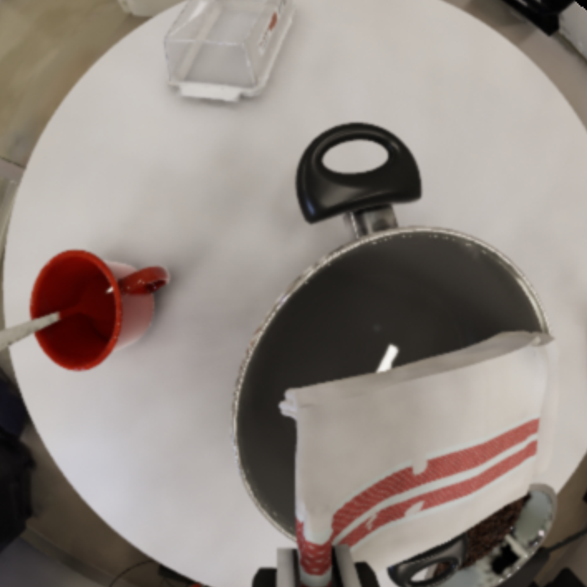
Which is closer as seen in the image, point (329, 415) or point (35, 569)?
point (329, 415)

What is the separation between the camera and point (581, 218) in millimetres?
303

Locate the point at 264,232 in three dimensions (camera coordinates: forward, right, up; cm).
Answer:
(27.9, -2.6, 5.5)

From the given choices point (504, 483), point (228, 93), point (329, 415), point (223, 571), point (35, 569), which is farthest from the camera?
point (35, 569)

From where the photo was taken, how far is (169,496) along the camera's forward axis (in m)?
0.276

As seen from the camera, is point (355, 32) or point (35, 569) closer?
point (355, 32)

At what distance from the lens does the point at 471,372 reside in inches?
4.36

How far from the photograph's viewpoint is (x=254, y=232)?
0.279 meters

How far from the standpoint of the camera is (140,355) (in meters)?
0.273

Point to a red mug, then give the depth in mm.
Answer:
(75, 267), 219 mm

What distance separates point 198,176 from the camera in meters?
0.275

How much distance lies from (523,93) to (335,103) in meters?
0.288

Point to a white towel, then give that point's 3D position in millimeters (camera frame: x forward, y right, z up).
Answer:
[393, 494], at (95, 39, -72)

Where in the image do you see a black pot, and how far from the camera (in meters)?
(349,194), 0.172 meters

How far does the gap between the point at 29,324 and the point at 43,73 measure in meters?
1.693

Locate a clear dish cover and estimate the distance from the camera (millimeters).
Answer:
[237,33], 197 millimeters

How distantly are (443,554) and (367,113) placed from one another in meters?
0.424

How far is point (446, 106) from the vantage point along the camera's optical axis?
11.37 inches

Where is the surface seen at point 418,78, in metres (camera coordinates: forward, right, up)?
(0.287, 0.144, 0.252)

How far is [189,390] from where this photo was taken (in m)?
0.277

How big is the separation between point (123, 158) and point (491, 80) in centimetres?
45.1
